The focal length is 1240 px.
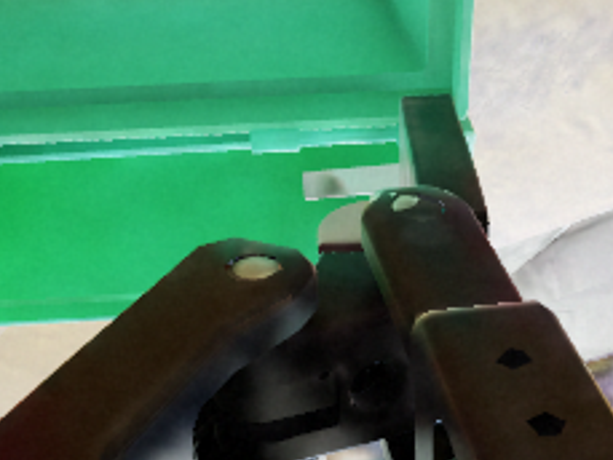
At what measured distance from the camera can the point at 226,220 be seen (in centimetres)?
31.4

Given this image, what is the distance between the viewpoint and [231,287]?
0.118 meters

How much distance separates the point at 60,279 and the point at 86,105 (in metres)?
0.077

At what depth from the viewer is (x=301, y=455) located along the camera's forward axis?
0.127m

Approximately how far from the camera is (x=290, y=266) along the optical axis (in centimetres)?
12.1

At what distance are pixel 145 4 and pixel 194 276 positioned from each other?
0.146 meters

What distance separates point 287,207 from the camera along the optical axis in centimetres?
31.5

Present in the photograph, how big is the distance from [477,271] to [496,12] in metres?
0.200

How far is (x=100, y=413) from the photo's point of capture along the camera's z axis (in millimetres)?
101

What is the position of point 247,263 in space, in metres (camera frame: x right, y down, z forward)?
(-0.006, 0.003, 0.122)

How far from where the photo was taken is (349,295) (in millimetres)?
127

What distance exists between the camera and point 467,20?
0.224m

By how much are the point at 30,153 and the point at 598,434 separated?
0.172 meters

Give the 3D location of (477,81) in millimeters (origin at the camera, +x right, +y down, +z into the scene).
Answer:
(46, -40, 331)

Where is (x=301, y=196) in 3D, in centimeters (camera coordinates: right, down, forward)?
(-0.1, -0.8, 31.6)

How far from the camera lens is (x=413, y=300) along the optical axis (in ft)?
0.370
